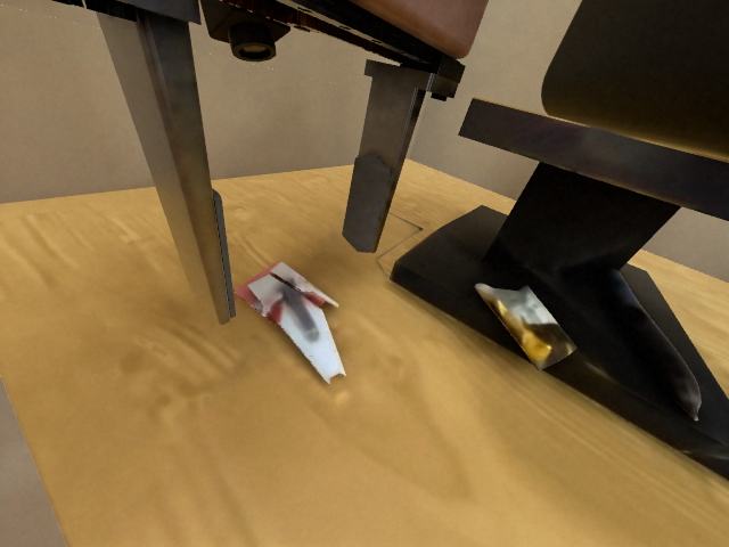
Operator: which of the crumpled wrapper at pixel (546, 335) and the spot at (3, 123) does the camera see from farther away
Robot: The spot at (3, 123)
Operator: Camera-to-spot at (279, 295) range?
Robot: Around 14.1 cm
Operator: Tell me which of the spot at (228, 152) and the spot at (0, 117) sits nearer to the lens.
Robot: The spot at (0, 117)
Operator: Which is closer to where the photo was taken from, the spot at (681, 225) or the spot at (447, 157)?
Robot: The spot at (681, 225)
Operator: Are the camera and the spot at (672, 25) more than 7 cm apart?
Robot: Yes
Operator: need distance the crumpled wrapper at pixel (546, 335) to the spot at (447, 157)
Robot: Around 50.6 cm
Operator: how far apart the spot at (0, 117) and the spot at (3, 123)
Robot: Around 0.3 cm
